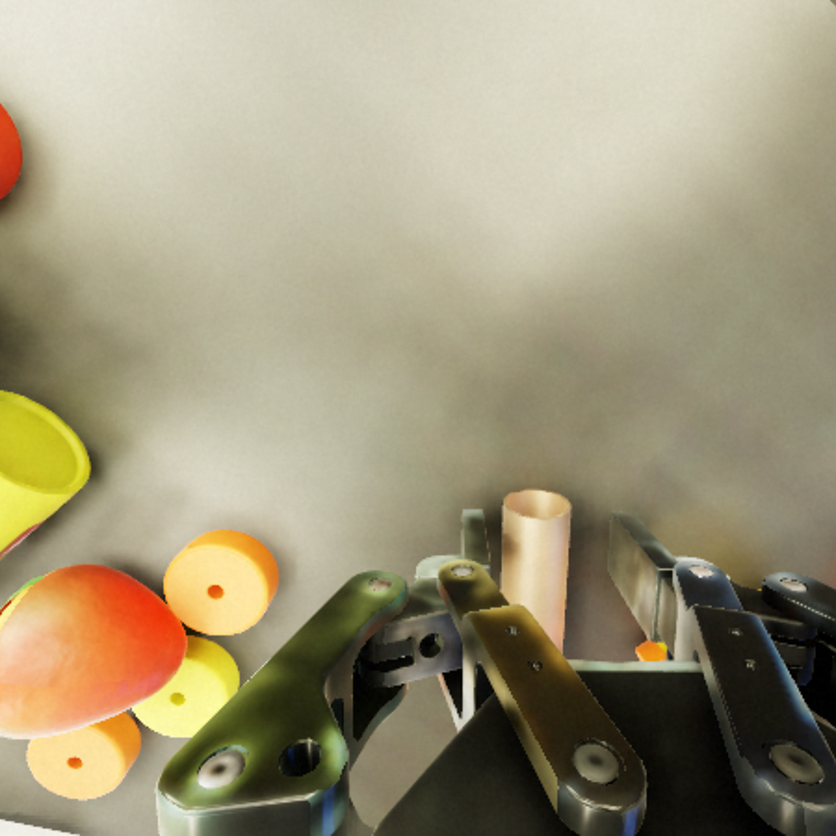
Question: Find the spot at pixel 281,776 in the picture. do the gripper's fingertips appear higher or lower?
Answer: Higher.

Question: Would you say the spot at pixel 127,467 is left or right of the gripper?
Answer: Left.

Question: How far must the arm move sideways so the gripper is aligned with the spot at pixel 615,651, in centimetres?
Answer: Right: 3.0 cm.

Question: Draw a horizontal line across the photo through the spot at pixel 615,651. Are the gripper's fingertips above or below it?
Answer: Above.

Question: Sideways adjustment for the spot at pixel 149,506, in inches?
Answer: Left: 5.2 in.

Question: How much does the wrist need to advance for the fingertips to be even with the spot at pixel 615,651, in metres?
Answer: About 0.011 m.

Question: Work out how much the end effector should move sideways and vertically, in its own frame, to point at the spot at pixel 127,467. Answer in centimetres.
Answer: Left: 13.7 cm, up: 2.4 cm.

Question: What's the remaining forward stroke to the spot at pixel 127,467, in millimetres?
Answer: About 5 mm.

